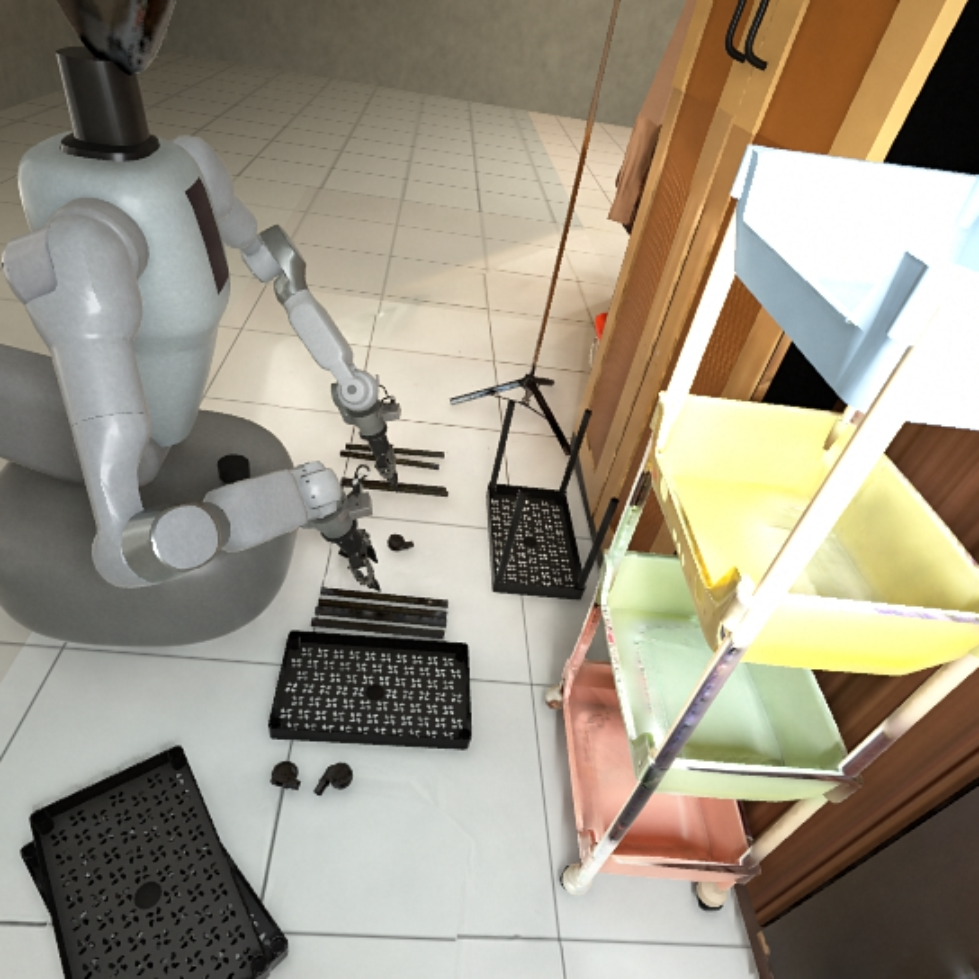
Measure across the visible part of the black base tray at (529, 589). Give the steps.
Physical size ≈ 22.6 cm
Edges: (489, 544), (575, 539)
Size in the image = sqrt((575 - 489)^2 + (544 - 539)^2) = 86 px
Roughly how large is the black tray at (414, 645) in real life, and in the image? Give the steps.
Physical size ≈ 37.5 cm
Edges: (277, 684), (471, 697)
Size in the image = sqrt((471 - 277)^2 + (697 - 684)^2) = 194 px
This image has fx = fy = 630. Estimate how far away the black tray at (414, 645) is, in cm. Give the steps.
Distance = focal length * physical size / size in the image = 630 * 37.5 / 194 = 121.8 cm
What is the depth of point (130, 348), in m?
0.776
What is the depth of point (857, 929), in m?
0.723
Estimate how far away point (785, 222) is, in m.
0.637
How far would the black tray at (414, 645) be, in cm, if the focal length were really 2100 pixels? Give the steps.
Distance = focal length * physical size / size in the image = 2100 * 37.5 / 194 = 405.9 cm
